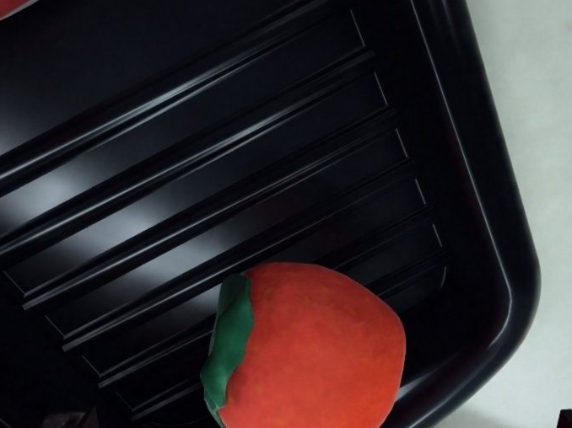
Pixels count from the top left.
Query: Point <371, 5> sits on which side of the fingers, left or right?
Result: right
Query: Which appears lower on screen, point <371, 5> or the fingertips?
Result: the fingertips
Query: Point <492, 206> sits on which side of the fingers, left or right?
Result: right
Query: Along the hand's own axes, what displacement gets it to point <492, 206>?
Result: right by 43 millimetres, up by 33 millimetres, forward by 30 millimetres
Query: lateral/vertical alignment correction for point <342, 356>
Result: right by 5 millimetres, up by 4 millimetres
